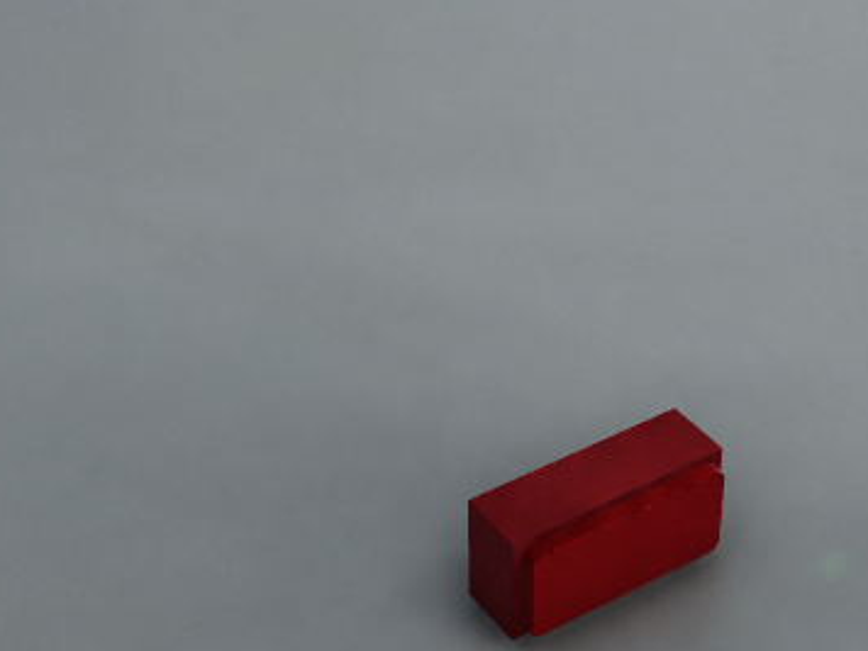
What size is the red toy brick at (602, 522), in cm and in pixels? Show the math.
Physical size ≈ 6.9 cm
Opposite edges: (468, 584), (721, 469)
Apparent size = sqrt((721 - 468)^2 + (584 - 469)^2) = 278 px
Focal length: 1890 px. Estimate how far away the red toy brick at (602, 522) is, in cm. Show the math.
Distance = focal length * physical size / apparent size = 1890 * 6.9 / 278 = 46.9 cm
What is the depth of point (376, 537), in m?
0.49
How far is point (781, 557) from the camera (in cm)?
48.5
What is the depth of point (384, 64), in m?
0.71
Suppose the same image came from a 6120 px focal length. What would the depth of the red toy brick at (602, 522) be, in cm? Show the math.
Distance = focal length * physical size / apparent size = 6120 * 6.9 / 278 = 151.9 cm
